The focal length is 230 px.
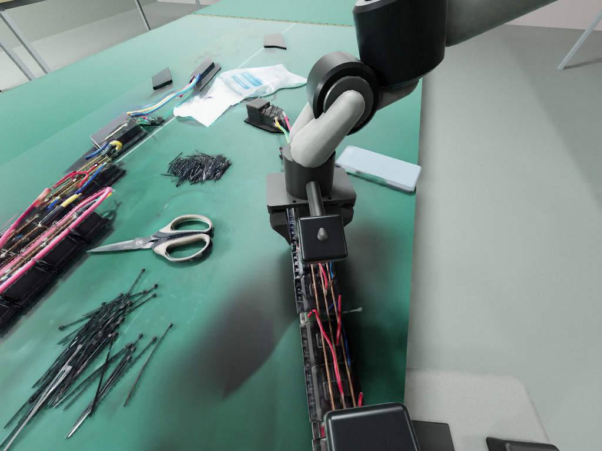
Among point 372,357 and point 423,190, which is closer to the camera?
point 372,357

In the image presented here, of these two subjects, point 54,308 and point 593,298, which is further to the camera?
point 593,298

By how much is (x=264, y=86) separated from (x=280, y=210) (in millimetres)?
539

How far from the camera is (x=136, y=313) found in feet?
0.985

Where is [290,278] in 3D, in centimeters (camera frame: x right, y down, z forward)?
(-1.4, 7.5, 32.6)

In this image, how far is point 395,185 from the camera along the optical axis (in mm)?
424

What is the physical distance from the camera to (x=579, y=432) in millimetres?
790

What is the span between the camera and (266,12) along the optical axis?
1.227 metres

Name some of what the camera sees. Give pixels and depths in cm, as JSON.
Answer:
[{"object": "long black strip", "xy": [34, 276], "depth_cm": 30.9}]

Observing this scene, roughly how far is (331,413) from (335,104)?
0.665 feet

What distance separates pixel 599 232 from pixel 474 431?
56.07 inches

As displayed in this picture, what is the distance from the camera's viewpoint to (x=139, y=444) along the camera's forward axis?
22.5 centimetres

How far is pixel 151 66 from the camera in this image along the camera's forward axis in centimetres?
80.1

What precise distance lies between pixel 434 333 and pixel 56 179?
1288 millimetres

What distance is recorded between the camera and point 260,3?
135.2cm

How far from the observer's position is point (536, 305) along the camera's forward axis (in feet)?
3.429

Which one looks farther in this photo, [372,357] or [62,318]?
[62,318]

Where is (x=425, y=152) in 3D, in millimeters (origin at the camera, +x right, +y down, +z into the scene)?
(920, -537, 1721)
